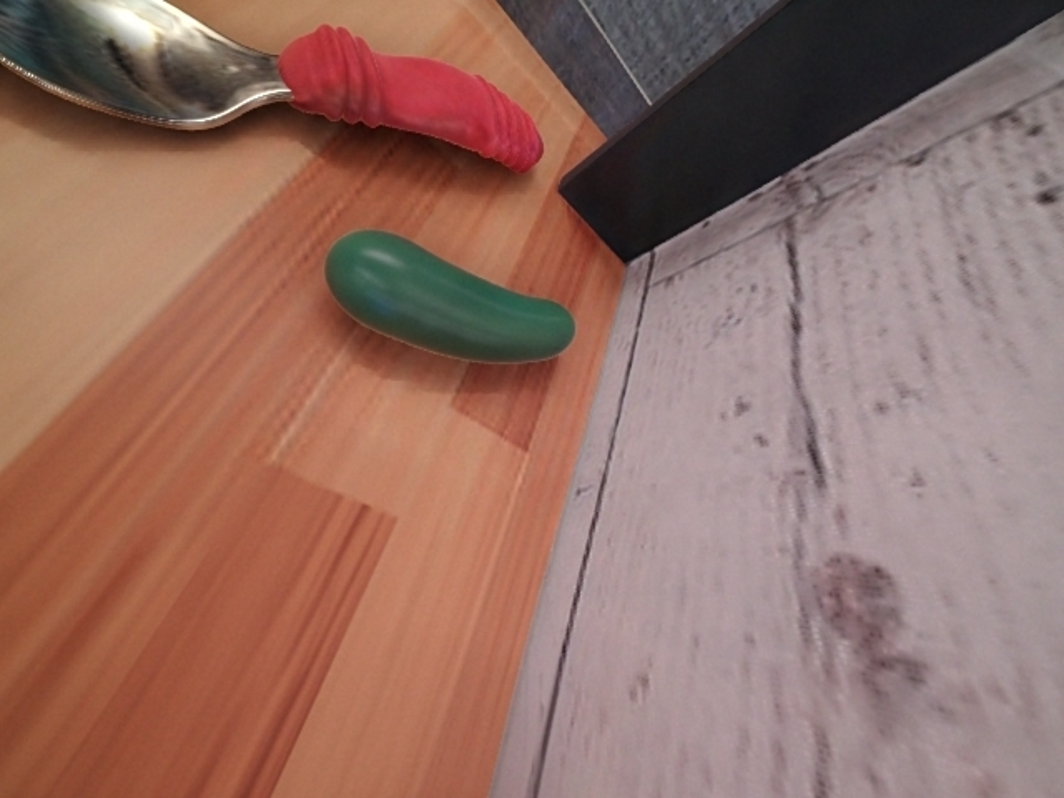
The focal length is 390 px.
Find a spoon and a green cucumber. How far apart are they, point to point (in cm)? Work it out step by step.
Spoon: at (125, 39), depth ≈ 7.7 cm
Green cucumber: at (492, 328), depth ≈ 9.6 cm
Gap across the image ≈ 8.9 cm
Depth gap = 9.6 − 7.7 = 1.9 cm
Straight-line distance = √(gap across the image² + depth gap²) = √(8.9² + 1.9²) = 9.1 cm
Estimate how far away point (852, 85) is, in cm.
10.5
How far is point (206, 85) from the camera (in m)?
0.082
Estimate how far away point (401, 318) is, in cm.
8.4
